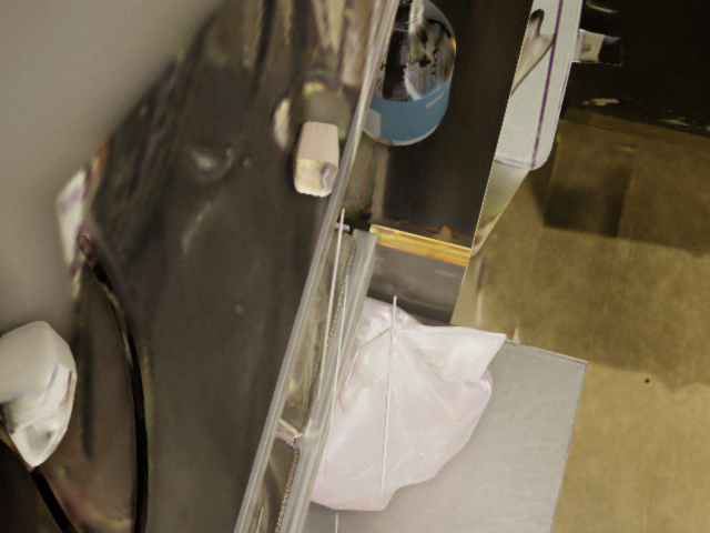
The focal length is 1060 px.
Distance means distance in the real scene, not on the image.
1. How far are pixel (545, 489) and pixel (313, 154) from each other? Tell me briefly.
Straight-line distance, pixel (545, 489) to pixel (313, 154): 59 cm.
2. Say the depth of the small pinkish-beige block at pixel (322, 139). Answer in a sentence.
Relative to the camera, the small pinkish-beige block at pixel (322, 139) sits at a depth of 58 cm.
3. I need to know: is pixel (313, 154) nearer the camera than pixel (458, 489) is? Yes or no?
Yes
4. What's the extra depth of pixel (621, 46) beyond pixel (520, 485)? Answer in a sentence.
Taking pixel (520, 485) as the reference, pixel (621, 46) is farther away by 57 cm.
5. From the camera, how far is pixel (545, 489)? Answer in a sentence.
The camera is separated from pixel (545, 489) by 104 cm.
6. Please report the distance between the lens and pixel (409, 327). Answer in a sentence.
The camera depth at pixel (409, 327) is 101 cm.
